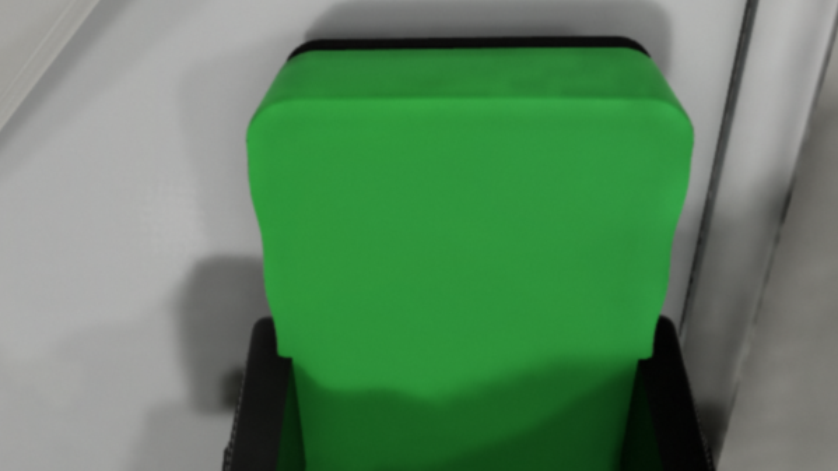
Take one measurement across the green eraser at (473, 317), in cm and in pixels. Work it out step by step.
True span ≈ 5.4 cm
Endpoints: (273, 317), (658, 317)
Span in pixels = 658 - 273 = 385 px
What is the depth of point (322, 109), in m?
0.09
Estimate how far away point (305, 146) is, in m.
0.09
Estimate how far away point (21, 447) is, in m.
0.17
